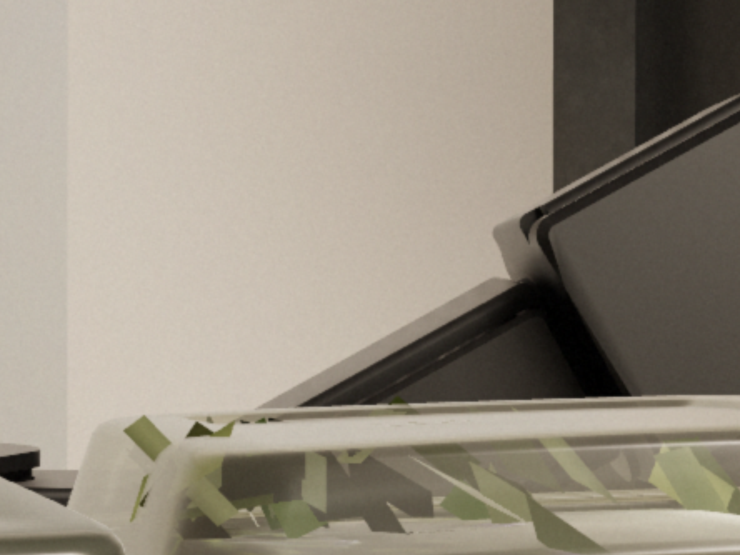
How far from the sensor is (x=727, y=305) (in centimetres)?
78.9

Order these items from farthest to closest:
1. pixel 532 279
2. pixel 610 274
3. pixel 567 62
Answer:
pixel 567 62
pixel 532 279
pixel 610 274

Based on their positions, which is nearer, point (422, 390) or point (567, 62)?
point (422, 390)

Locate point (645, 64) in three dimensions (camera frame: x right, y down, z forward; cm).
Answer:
(10.4, -8.0, 109.6)

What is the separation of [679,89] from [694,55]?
0.052 feet

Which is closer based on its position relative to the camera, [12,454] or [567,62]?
[12,454]

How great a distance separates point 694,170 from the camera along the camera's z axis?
0.789 m

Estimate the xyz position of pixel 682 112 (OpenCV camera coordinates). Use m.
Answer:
(0.119, -0.063, 1.113)

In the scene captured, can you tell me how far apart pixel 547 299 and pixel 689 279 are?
0.054 meters

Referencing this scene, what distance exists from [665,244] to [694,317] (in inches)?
0.84

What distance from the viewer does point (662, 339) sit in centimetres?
78.8

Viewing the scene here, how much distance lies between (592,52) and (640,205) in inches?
12.78

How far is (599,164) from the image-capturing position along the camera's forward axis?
43.50 inches

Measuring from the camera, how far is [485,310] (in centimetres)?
81.6

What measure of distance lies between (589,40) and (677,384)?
340 millimetres

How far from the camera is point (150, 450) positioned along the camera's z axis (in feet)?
1.212

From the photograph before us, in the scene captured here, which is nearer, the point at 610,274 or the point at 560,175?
the point at 610,274

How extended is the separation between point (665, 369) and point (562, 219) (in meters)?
0.049

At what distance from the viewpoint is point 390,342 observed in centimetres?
84.6

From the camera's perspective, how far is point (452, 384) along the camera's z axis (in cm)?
80.6

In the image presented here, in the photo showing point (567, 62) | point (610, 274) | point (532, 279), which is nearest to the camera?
point (610, 274)

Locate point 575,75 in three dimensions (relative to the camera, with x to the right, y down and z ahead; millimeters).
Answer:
(78, -77, 1112)

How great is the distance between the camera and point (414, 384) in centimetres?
80.5
